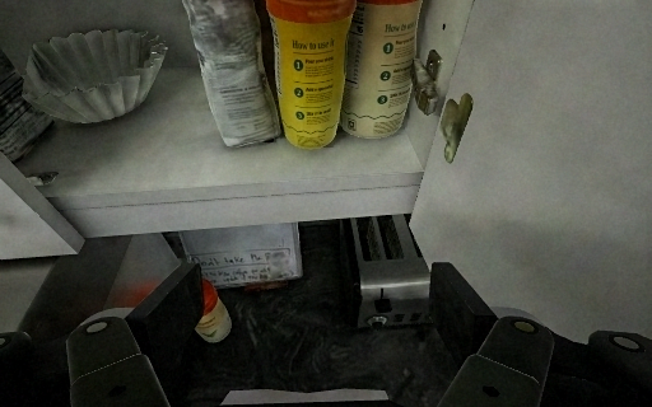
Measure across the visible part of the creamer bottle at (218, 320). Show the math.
True span ≈ 7.9 cm
Edges: (204, 339), (227, 310)
Apparent span = sqrt((227 - 204)^2 + (339 - 310)^2) = 37 px
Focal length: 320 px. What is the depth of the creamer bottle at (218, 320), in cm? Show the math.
Distance from the camera = focal length * true span / apparent span = 320 * 7.9 / 37 = 68.3 cm
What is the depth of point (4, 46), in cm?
47.3
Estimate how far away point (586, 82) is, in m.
0.140
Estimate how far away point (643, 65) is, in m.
0.117
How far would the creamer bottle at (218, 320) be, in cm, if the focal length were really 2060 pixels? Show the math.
Distance from the camera = focal length * true span / apparent span = 2060 * 7.9 / 37 = 439.8 cm
